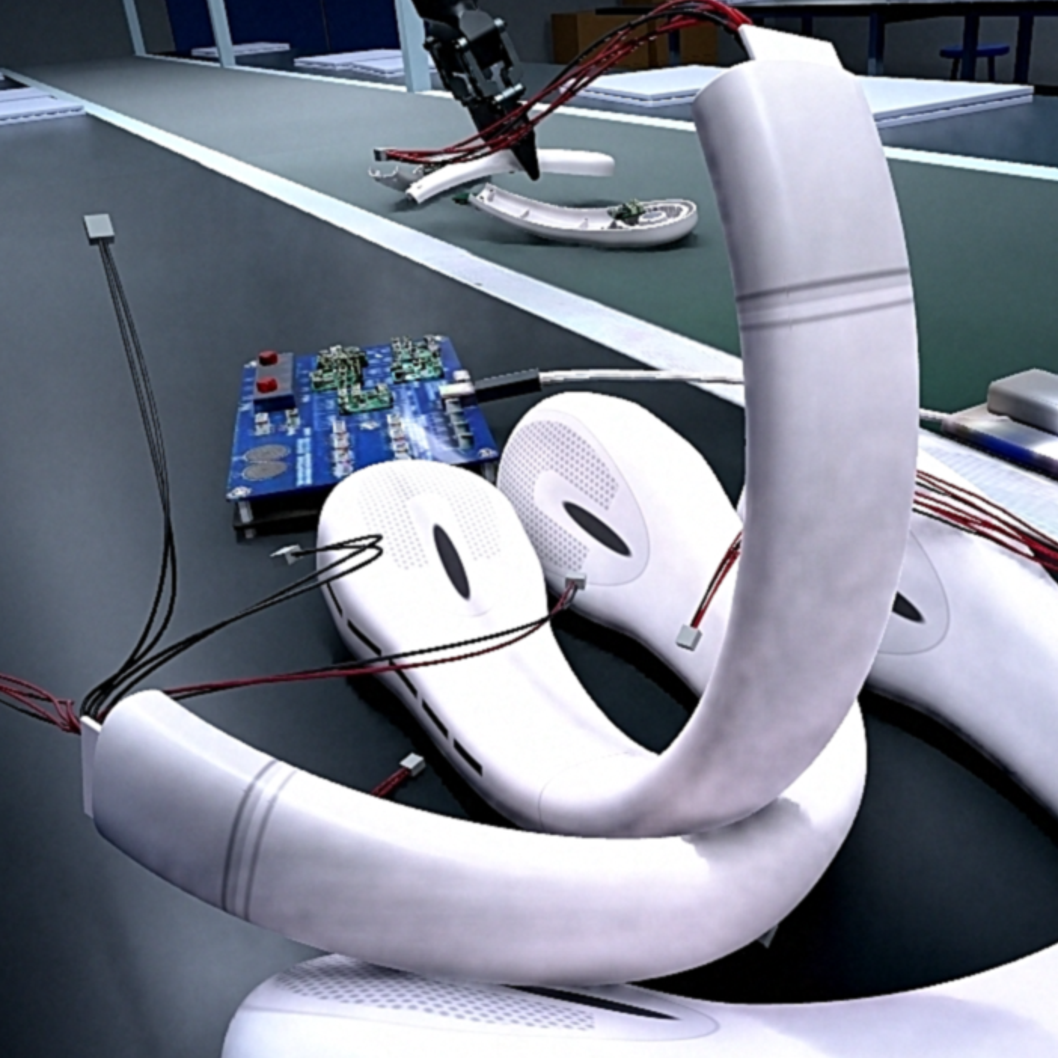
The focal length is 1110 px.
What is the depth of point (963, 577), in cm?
26.6
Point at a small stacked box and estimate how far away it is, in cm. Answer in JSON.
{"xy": [1031, 443], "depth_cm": 41.8}
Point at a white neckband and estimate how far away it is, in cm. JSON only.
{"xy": [261, 840], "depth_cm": 15.9}
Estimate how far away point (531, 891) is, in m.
0.16
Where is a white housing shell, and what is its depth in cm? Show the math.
Position in the image: (657, 223)
Opposite edges: (476, 208), (694, 228)
Size in pixels = √((694 − 476)² + (228 − 208)²) = 219 px
Physical size ≈ 16.7 cm
Distance = focal length × physical size / size in pixels = 1110 × 16.7 / 219 = 84.6 cm
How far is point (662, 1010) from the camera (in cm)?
17.6
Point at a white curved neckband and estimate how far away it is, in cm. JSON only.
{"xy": [847, 425], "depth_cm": 13.7}
